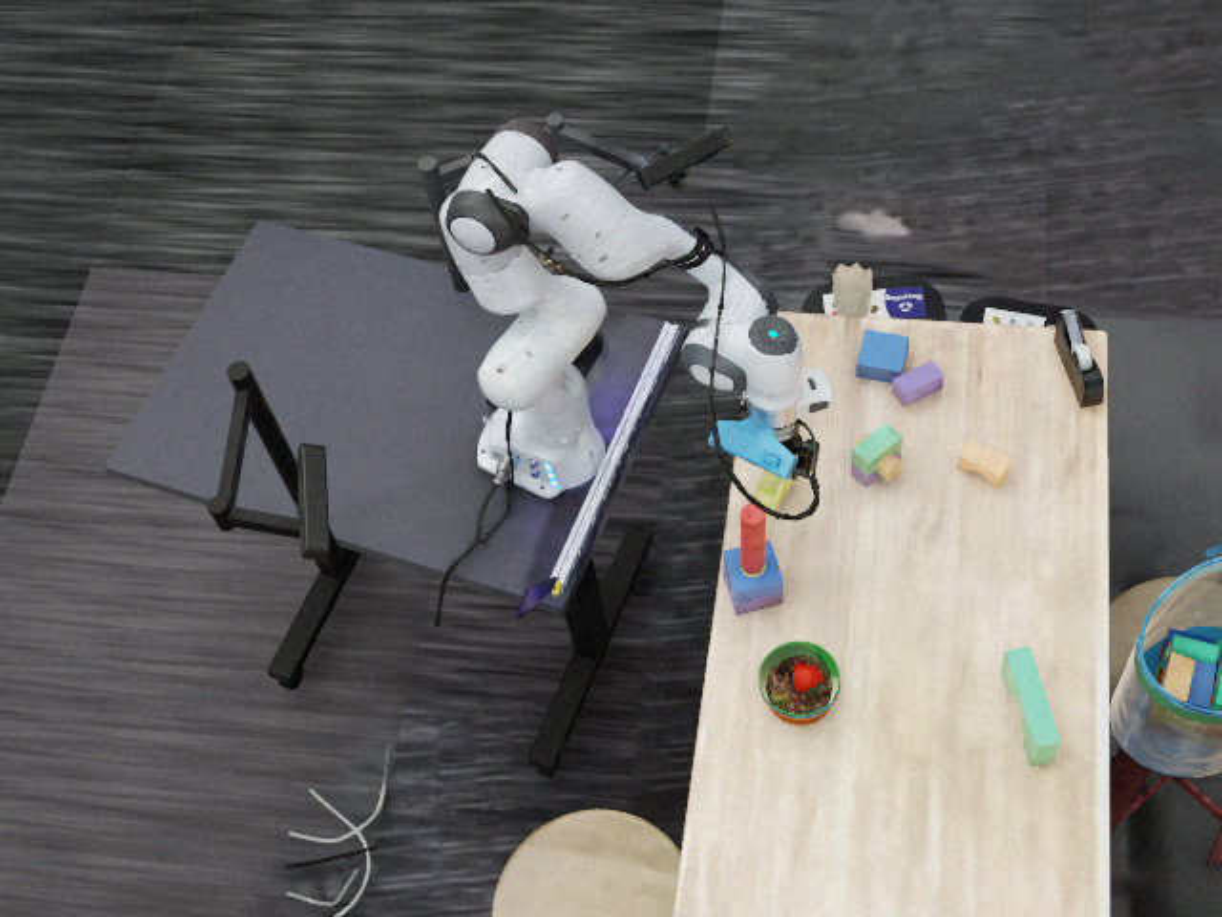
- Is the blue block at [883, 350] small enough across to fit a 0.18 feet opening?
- No.
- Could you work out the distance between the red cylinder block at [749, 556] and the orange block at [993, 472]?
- 1.4 feet.
